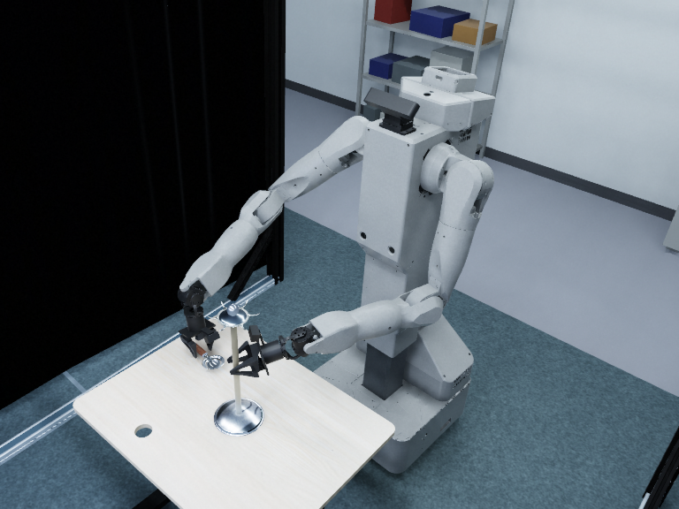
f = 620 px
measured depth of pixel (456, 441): 263 cm.
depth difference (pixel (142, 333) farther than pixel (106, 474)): 69 cm.
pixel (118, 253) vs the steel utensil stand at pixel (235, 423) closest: The steel utensil stand at pixel (235, 423).
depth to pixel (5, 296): 242 cm.
